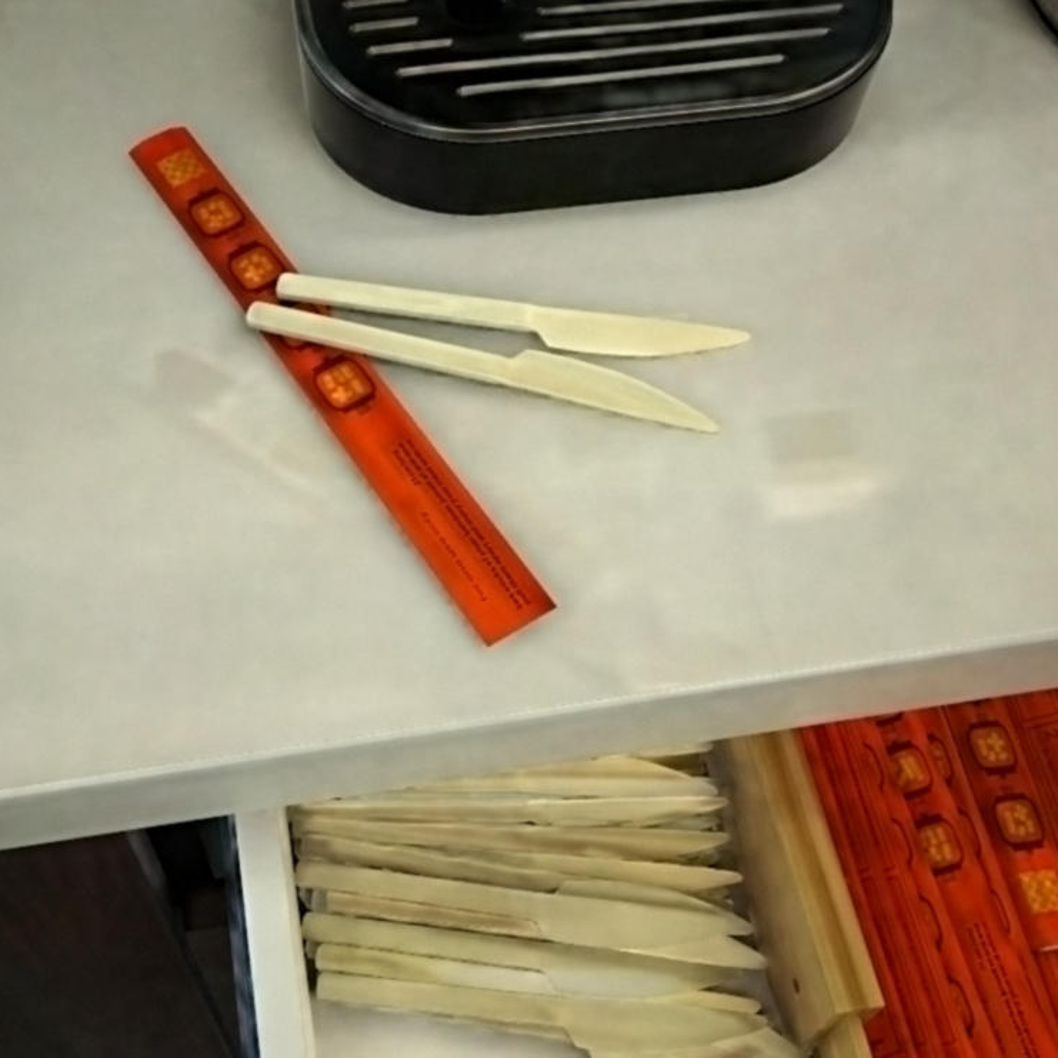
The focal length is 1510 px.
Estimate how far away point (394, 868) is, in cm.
52.4
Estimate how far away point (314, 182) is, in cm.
51.5
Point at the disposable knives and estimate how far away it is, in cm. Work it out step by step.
Location: (496, 835)
Opposite edges: (292, 832), (695, 852)
Apparent size = sqrt((695 - 292)**2 + (852 - 832)**2) = 403 px
True size ~ 13.9 cm
Depth = focal length * true size / apparent size = 1510 * 13.9 / 403 = 52.1 cm
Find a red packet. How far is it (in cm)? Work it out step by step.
Location: (980, 718)
Opposite edges: (988, 834), (1044, 814)
Apparent size = sqrt((1044 - 988)**2 + (834 - 814)**2) = 59 px
True size ~ 2.2 cm
Depth = focal length * true size / apparent size = 1510 * 2.2 / 59 = 56.3 cm
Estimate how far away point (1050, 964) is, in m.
0.506
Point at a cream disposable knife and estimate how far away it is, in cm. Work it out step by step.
Location: (533, 363)
Opposite edges: (251, 305), (696, 409)
Apparent size = sqrt((696 - 251)**2 + (409 - 305)**2) = 457 px
True size ~ 14.2 cm
Depth = focal length * true size / apparent size = 1510 * 14.2 / 457 = 46.9 cm
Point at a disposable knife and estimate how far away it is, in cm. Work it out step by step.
Location: (641, 1025)
Opposite edges: (317, 997), (735, 1036)
Apparent size = sqrt((735 - 317)**2 + (1036 - 997)**2) = 420 px
True size ~ 13.9 cm
Depth = focal length * true size / apparent size = 1510 * 13.9 / 420 = 50.0 cm
